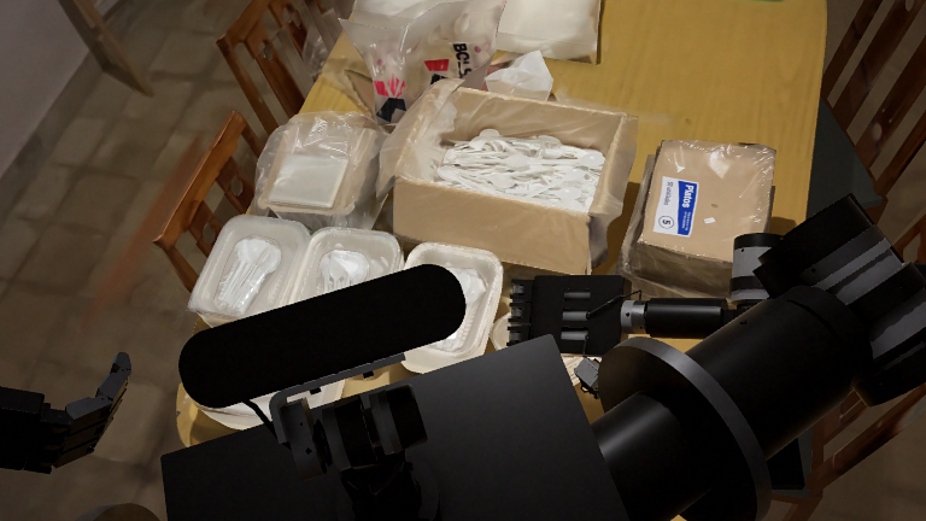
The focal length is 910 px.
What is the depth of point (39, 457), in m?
1.091
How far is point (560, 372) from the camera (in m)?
0.639
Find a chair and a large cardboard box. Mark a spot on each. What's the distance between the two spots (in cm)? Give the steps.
Chair: pixel (256, 30), depth: about 170.3 cm
Large cardboard box: pixel (550, 240), depth: about 133.9 cm
Difference across the image: about 64.9 cm
Depth difference = 170.3 - 133.9 = 36.4 cm
Total distance = sqrt(difference across the image^2 + depth difference^2) = sqrt(64.9^2 + 36.4^2) = 74.4 cm
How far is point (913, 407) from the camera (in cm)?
120.7
